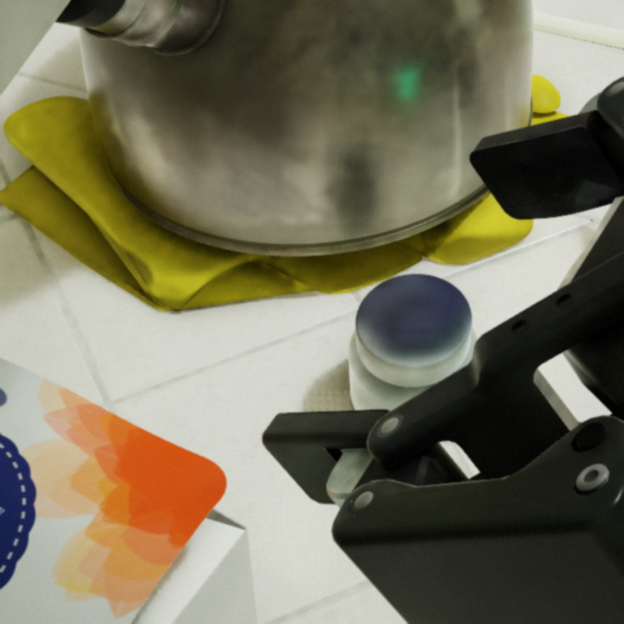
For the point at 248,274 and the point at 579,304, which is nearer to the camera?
the point at 579,304

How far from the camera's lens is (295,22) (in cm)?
48.1

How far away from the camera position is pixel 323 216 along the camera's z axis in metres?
0.526

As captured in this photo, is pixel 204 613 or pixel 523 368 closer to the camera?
pixel 523 368

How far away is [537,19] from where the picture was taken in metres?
0.653

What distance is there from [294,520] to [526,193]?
0.204 meters

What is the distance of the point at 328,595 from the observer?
47.5cm

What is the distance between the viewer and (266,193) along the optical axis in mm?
519

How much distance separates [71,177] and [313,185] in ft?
0.372

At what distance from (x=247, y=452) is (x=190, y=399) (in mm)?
33

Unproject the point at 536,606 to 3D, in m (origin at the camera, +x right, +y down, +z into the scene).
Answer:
(0.036, 0.047, 0.217)

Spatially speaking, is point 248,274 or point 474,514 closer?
point 474,514

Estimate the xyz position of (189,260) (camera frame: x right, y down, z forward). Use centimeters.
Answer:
(-4.9, -2.1, 55.2)

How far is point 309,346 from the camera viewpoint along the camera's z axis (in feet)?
1.772

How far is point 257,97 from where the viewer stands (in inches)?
19.39

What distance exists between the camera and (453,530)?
8.41 inches

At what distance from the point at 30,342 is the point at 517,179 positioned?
27.5cm

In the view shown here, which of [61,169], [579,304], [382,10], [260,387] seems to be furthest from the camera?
[61,169]

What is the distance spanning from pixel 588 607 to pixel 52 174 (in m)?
0.406

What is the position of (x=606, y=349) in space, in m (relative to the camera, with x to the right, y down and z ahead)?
(0.050, 0.006, 0.231)

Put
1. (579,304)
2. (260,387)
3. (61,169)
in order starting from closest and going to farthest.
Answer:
(579,304)
(260,387)
(61,169)

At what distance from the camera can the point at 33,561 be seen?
32.6 cm

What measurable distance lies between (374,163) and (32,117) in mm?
160
